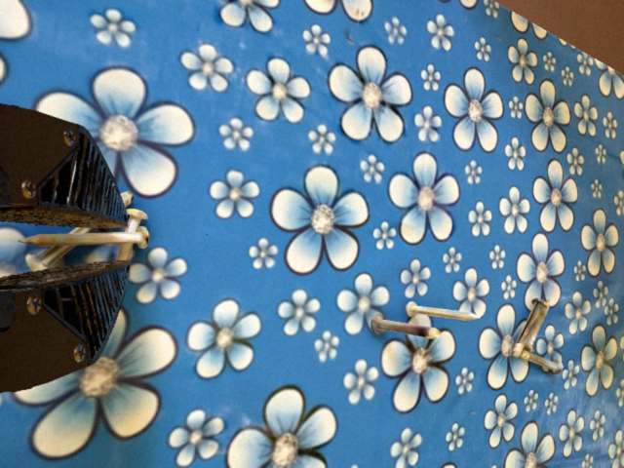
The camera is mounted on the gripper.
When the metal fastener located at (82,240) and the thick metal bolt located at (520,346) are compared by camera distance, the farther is the thick metal bolt.
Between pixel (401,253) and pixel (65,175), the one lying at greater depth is pixel (401,253).
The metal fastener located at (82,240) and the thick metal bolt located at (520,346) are 0.300 metres apart.
